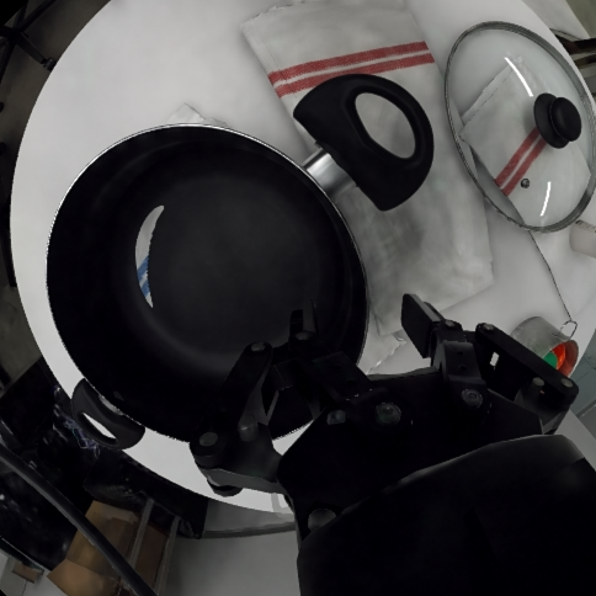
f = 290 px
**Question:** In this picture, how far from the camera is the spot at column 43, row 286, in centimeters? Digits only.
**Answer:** 28.1

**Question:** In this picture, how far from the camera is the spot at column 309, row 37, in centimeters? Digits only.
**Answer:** 18.1

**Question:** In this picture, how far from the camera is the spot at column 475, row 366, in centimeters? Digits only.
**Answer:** 8.3

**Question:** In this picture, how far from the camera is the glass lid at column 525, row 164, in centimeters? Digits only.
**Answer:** 19.5

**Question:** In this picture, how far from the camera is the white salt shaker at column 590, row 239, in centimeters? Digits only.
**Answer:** 20.9

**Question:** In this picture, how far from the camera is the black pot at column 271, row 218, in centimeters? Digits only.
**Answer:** 24.9

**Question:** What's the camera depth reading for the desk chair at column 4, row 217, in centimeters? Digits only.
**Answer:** 74.8

